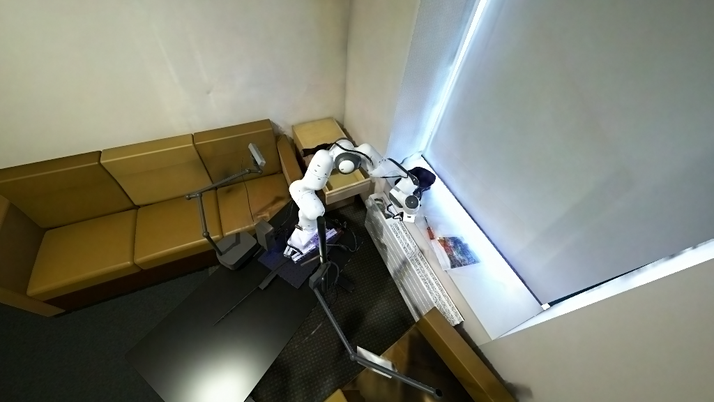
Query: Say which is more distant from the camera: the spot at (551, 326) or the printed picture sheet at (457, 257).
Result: the printed picture sheet at (457, 257)
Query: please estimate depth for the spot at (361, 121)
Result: 2.19 m
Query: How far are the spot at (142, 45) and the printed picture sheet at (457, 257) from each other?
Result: 2.25 m
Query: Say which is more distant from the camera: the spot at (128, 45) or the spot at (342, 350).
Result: the spot at (342, 350)
